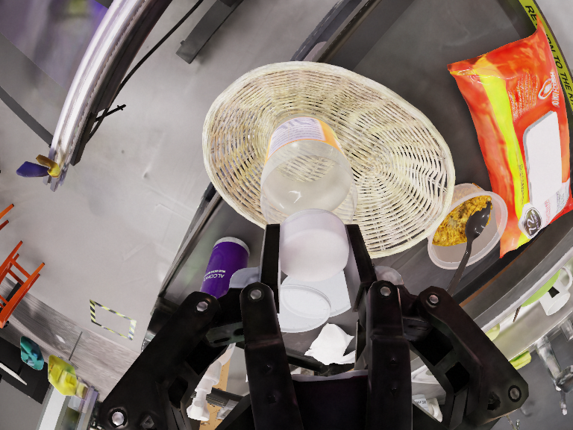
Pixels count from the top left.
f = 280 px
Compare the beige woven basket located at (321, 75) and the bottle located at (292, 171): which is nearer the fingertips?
The bottle.
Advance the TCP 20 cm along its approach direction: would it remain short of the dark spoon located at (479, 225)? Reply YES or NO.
NO.
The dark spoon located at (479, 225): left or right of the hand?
Right.
